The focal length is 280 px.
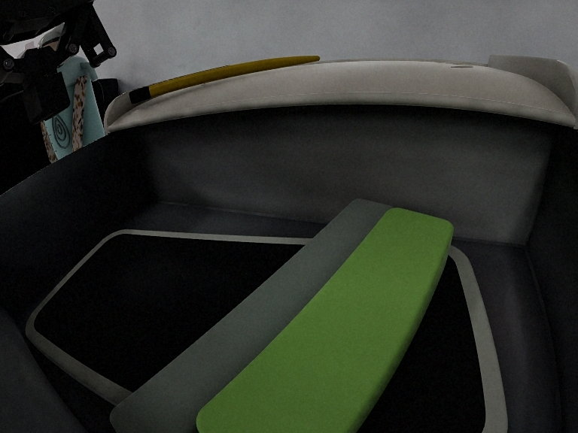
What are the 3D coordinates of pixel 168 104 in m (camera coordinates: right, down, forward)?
(-0.062, -0.058, 0.128)

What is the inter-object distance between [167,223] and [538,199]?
0.187 meters

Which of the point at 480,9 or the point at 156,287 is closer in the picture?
the point at 156,287

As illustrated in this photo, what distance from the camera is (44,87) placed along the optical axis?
0.260 feet

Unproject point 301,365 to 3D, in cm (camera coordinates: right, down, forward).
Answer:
(0.2, 2.6, 4.5)

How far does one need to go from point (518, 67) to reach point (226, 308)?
0.167 m

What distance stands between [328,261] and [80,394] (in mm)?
95

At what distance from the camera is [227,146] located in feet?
0.440

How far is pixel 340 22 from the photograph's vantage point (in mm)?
293

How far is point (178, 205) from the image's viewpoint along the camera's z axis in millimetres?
174

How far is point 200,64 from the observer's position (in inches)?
17.58

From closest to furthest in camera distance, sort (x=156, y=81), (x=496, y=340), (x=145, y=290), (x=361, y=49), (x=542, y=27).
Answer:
1. (x=496, y=340)
2. (x=145, y=290)
3. (x=542, y=27)
4. (x=361, y=49)
5. (x=156, y=81)

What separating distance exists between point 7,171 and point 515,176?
2.117ft

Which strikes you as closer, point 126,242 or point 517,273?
point 517,273

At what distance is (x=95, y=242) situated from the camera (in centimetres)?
14.6

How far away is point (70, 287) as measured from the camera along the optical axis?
0.092m

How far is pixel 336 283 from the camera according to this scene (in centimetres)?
6.1
